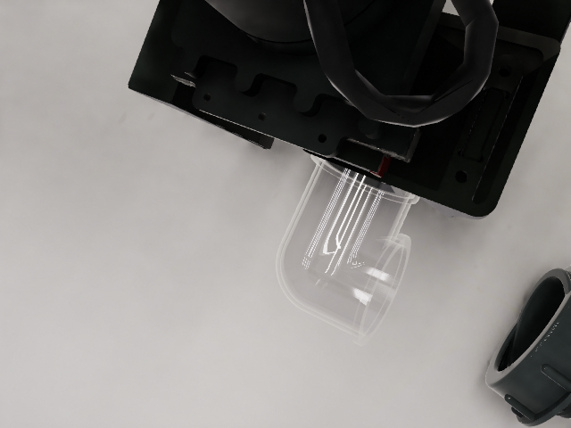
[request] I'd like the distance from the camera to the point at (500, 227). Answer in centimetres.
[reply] About 29.0 centimetres.
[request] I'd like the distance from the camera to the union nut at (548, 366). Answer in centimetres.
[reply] About 21.9 centimetres.
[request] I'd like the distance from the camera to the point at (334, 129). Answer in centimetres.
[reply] About 17.0 centimetres.
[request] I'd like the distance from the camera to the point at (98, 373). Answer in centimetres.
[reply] About 28.9 centimetres.
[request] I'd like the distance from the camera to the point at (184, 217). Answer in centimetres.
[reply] About 30.0 centimetres.
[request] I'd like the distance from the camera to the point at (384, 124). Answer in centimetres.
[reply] About 16.3 centimetres.
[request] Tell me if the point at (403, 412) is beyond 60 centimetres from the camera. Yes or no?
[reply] No
